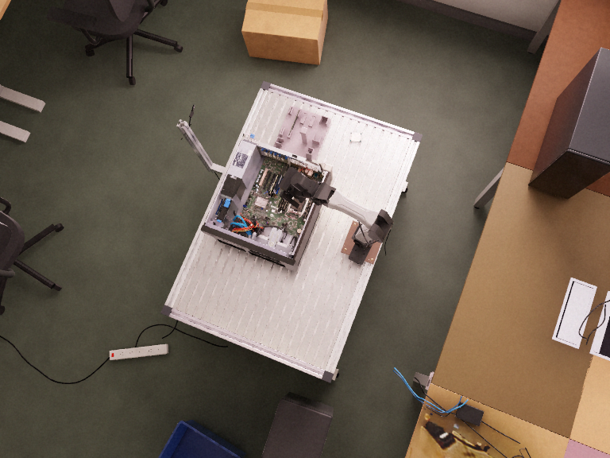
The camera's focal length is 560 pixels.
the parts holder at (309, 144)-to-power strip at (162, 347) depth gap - 0.6 m
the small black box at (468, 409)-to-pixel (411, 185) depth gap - 1.0 m
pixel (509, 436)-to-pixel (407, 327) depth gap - 0.9 m
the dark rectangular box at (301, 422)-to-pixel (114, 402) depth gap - 0.5 m
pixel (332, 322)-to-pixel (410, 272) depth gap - 0.8 m
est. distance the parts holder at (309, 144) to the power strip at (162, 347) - 1.5 m
